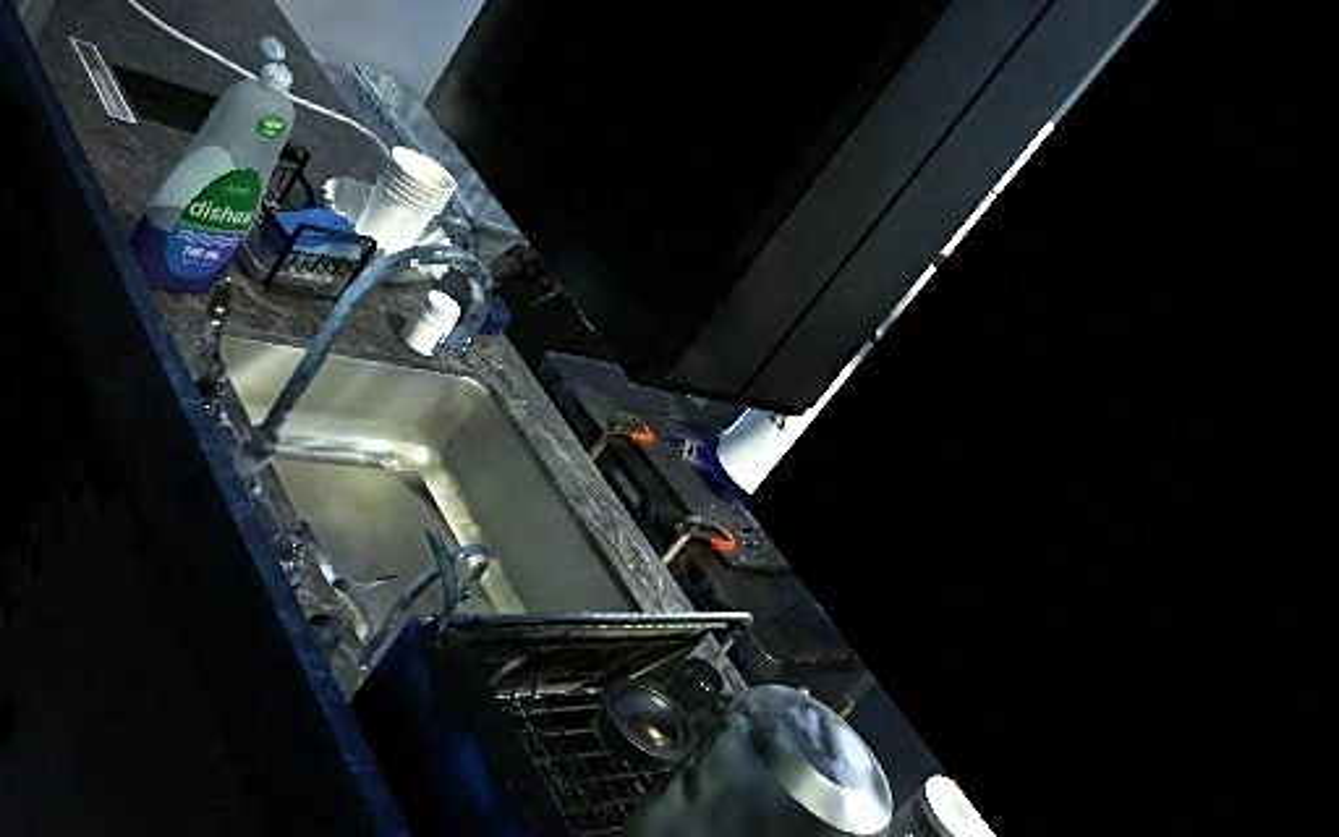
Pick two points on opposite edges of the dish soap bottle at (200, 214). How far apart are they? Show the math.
Real span ≈ 24.2 cm
Opposite edges: (157, 290), (272, 89)
Apparent span = √((272 − 157)² + (290 − 89)²) = 232 px
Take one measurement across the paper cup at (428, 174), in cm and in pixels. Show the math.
Real span ≈ 8.5 cm
Opposite edges: (392, 156), (454, 187)
Apparent span = √((454 − 392)² + (187 − 156)²) = 69 px
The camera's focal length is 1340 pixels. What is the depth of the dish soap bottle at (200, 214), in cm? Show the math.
Distance from the camera = focal length × real span / apparent span = 1340 × 24.2 / 232 = 139.8 cm
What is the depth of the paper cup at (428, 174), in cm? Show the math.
Distance from the camera = focal length × real span / apparent span = 1340 × 8.5 / 69 = 165.1 cm
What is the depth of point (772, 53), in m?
0.750
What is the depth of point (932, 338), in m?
0.606
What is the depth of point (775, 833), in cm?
94.3
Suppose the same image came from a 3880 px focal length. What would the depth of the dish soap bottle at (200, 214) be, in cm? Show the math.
Distance from the camera = focal length × real span / apparent span = 3880 × 24.2 / 232 = 404.7 cm
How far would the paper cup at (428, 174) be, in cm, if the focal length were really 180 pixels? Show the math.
Distance from the camera = focal length × real span / apparent span = 180 × 8.5 / 69 = 22.2 cm
